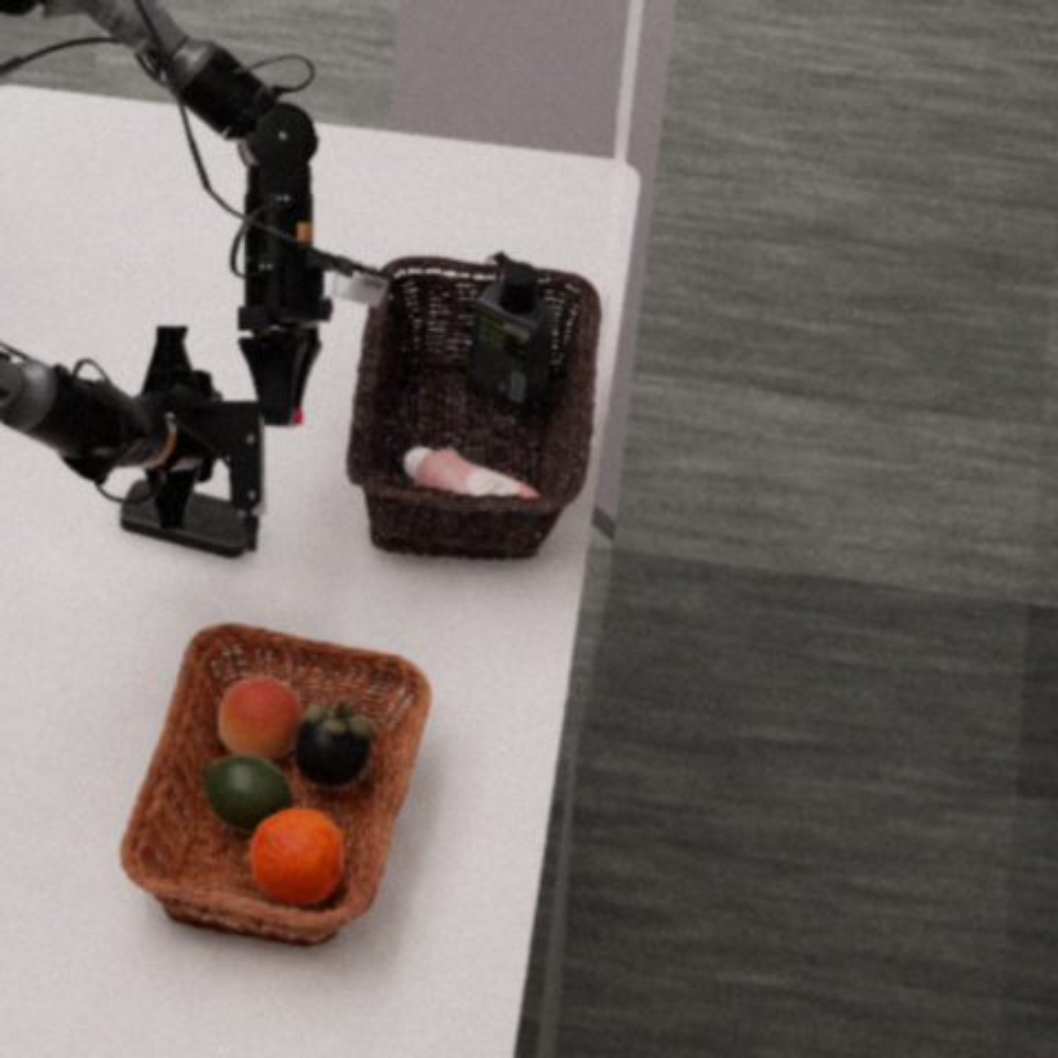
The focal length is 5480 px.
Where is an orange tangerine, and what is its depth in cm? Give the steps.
Position in the image: (287, 843)
Endpoints: (296, 809), (296, 903)
Size in pixels = 903 − 809 = 94 px
Real size ≈ 7.3 cm
Depth = focal length × real size ÷ size in pixels = 5480 × 7.3 ÷ 94 = 425.6 cm
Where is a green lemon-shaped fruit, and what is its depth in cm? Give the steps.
Position in the image: (245, 790)
Endpoints: (210, 808), (281, 773)
Size in pixels = √((281 − 210)² + (808 − 773)²) = 79 px
Real size ≈ 6.3 cm
Depth = focal length × real size ÷ size in pixels = 5480 × 6.3 ÷ 79 = 437.0 cm
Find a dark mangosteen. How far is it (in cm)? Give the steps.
Position in the image: (342, 750)
Endpoints: (332, 708), (332, 788)
Size in pixels = 788 − 708 = 80 px
Real size ≈ 6.4 cm
Depth = focal length × real size ÷ size in pixels = 5480 × 6.4 ÷ 80 = 438.4 cm
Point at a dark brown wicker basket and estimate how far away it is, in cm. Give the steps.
Position in the image: (424, 519)
Endpoints: (353, 394), (592, 423)
Size in pixels = √((592 − 353)² + (423 − 394)²) = 241 px
Real size ≈ 20.2 cm
Depth = focal length × real size ÷ size in pixels = 5480 × 20.2 ÷ 241 = 459.3 cm
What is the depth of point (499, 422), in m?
4.725
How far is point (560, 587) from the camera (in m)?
4.593
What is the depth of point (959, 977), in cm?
530.3
